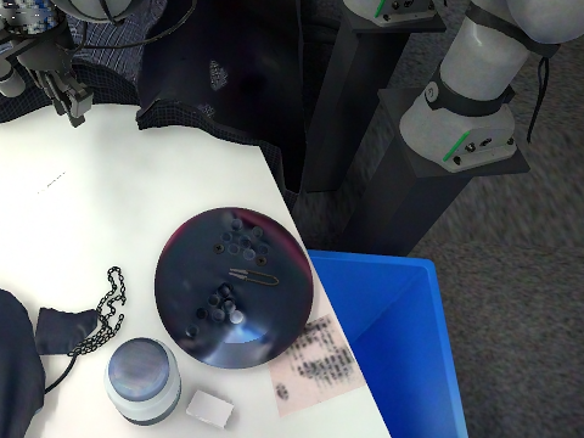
Say which is nearer to the lens: the red rimmed dark dish at (177, 271) or the cylindrical container at (141, 378).
cylindrical container
Point (195, 235) and the small white box at (208, 414): distance? Give it in centimeters.
26.7
Need to know the nearer one: point (7, 346) or the printed paper slip at (326, 374).
point (7, 346)
How far away from the viewer does point (310, 404) sit? Give it in centimeters.
61.9
